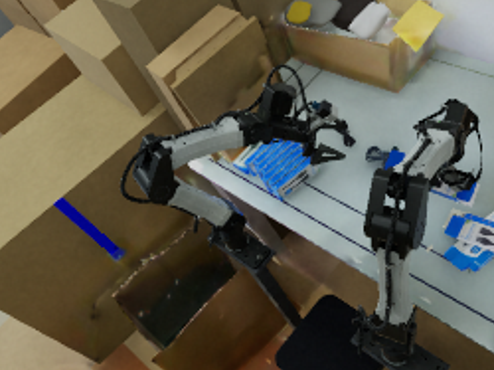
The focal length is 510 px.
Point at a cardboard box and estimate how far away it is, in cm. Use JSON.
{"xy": [224, 18], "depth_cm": 143.2}
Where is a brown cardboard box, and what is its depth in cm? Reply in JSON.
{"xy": [360, 26], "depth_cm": 151.4}
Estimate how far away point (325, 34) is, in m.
1.589
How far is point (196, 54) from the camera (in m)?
1.388
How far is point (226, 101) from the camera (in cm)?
147.5
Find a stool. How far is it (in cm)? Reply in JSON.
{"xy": [332, 359], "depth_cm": 148.1}
